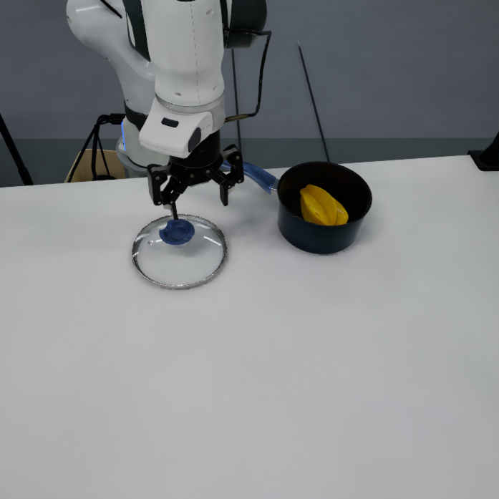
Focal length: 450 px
The real width of the clear glass lid is roughly 7 in.
Measured from the camera, the saucepan is 35 in away.
Seen from the camera, the clear glass lid lies at a depth of 32 in.
